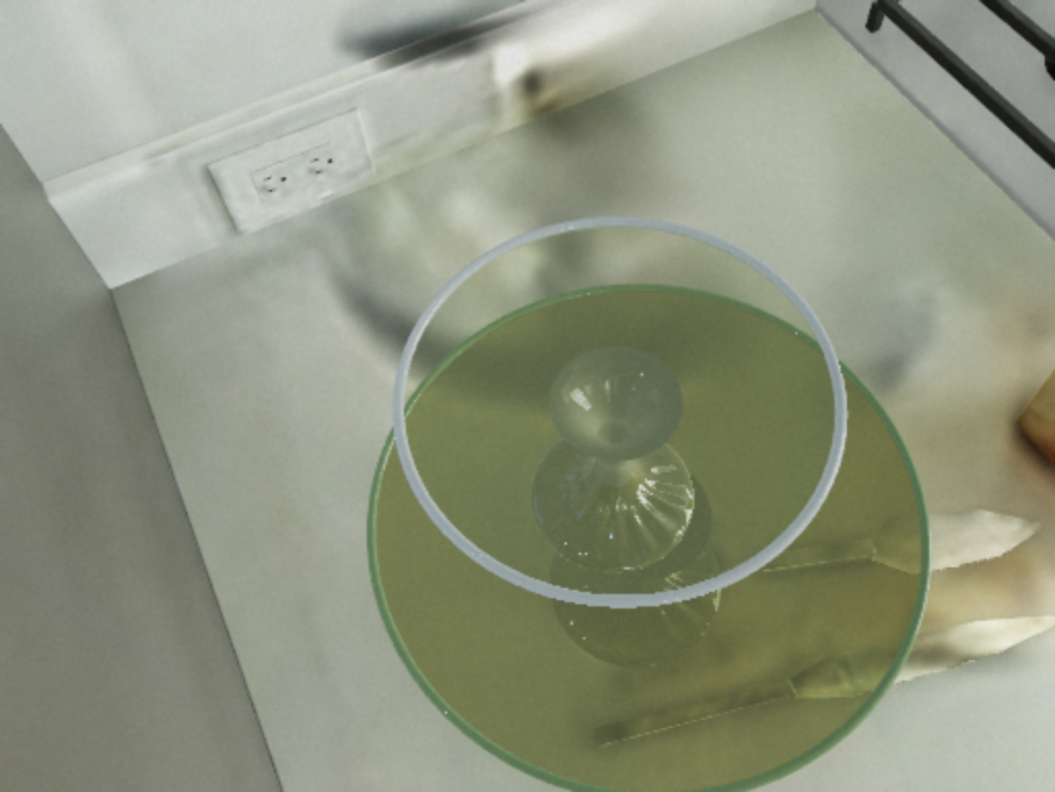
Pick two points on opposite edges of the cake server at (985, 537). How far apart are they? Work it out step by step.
True size ≈ 3.2 cm
Endpoints: (982, 509), (988, 558)
Size in pixels = √((988 − 982)² + (558 − 509)²) = 49 px
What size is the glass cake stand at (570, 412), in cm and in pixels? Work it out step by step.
True size ≈ 19.6 cm
Endpoints: (394, 412), (846, 412)
Size in pixels = 846 − 394 = 452 px
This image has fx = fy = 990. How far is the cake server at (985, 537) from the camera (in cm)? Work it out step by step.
Distance from the camera = focal length × true size / size in pixels = 990 × 3.2 / 49 = 64.7 cm
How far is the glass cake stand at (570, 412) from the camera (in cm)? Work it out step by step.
Distance from the camera = focal length × true size / size in pixels = 990 × 19.6 / 452 = 42.9 cm
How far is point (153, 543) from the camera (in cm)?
53.8
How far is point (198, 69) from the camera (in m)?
0.68
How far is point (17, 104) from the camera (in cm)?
64.2
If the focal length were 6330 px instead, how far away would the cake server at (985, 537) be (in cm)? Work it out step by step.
Distance from the camera = focal length × true size / size in pixels = 6330 × 3.2 / 49 = 413.4 cm
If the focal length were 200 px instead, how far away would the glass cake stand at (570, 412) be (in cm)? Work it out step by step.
Distance from the camera = focal length × true size / size in pixels = 200 × 19.6 / 452 = 8.7 cm
